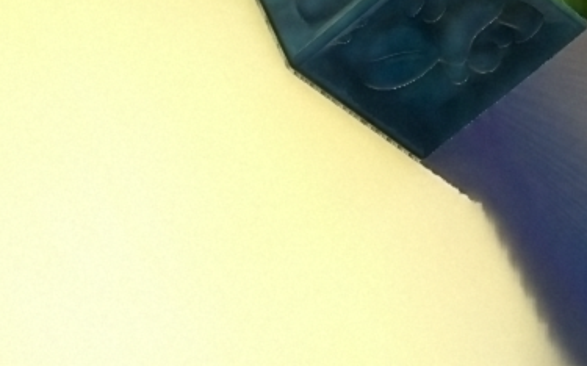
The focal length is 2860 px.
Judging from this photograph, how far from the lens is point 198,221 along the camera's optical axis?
55.1 centimetres

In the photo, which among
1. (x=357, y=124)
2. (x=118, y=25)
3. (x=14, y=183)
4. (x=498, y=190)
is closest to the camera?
(x=14, y=183)

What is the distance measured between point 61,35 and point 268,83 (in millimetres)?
95

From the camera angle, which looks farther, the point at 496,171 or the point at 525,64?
the point at 496,171

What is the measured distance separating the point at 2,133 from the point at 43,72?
0.123 ft

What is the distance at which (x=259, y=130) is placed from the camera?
618 millimetres

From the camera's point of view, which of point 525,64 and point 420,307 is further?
point 525,64

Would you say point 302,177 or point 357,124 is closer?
point 302,177

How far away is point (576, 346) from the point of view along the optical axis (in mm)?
705

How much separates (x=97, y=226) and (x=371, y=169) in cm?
16.5

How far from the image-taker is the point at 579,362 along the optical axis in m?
0.698

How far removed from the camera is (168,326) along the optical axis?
504mm

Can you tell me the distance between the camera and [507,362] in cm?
65.1

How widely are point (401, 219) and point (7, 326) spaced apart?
218 millimetres

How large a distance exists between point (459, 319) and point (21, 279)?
19.4 centimetres

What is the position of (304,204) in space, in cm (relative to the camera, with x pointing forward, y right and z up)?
(60.9, 0.2, -0.4)

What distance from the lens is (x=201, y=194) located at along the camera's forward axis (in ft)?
1.844

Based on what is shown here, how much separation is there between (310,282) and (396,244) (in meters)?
0.066

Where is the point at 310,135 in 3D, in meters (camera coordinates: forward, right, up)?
(0.645, 0.004, 0.011)

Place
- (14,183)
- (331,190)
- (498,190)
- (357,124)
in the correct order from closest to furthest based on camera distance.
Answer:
(14,183) < (331,190) < (357,124) < (498,190)

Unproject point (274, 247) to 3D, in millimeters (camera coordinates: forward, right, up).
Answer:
(576, -4, -13)

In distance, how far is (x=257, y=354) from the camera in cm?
53.0

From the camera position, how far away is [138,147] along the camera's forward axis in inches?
21.72
